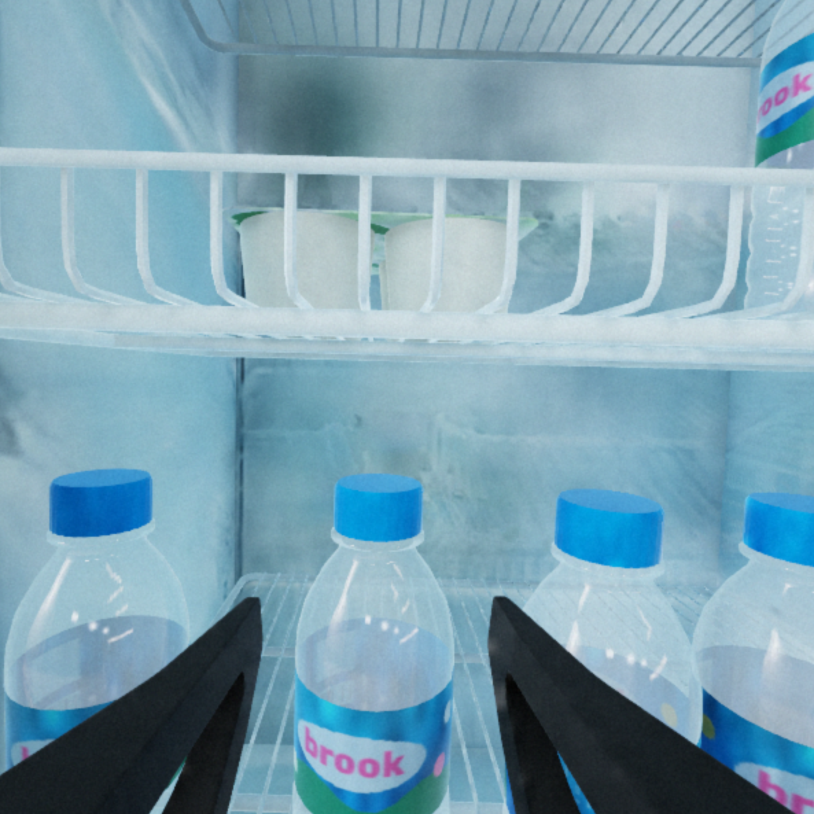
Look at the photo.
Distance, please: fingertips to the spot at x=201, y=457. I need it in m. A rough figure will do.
0.35 m
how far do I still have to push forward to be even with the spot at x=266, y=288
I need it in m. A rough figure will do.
0.12 m
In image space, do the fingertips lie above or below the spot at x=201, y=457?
below
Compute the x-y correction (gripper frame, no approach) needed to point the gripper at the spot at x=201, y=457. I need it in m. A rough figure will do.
0.15 m left and 0.11 m down
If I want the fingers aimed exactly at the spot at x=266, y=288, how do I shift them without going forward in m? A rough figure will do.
0.05 m left and 0.06 m up
